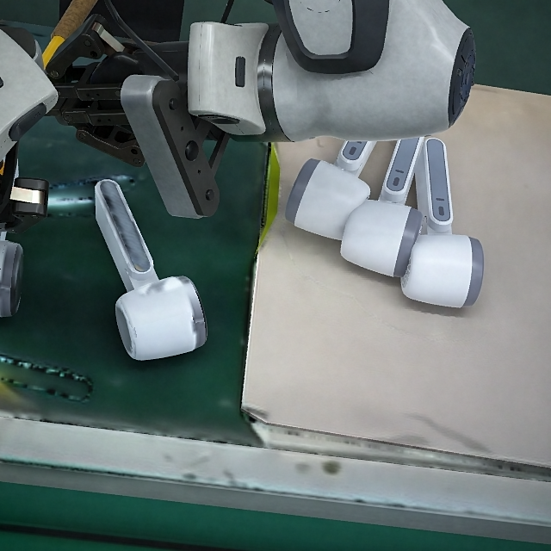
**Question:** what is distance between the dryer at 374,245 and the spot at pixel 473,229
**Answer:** 12.9cm.

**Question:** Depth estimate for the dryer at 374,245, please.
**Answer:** 109.8cm.

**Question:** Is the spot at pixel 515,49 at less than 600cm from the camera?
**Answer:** Yes.

